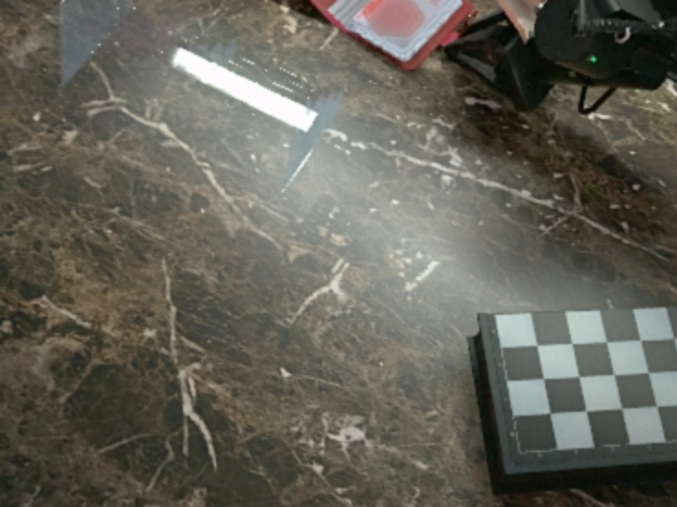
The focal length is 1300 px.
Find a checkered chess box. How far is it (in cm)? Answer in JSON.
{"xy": [644, 405], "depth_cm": 95.3}
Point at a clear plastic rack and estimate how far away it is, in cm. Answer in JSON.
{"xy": [119, 26], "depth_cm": 100.0}
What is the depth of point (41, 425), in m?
0.876
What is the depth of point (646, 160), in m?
1.142
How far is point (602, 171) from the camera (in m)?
1.123
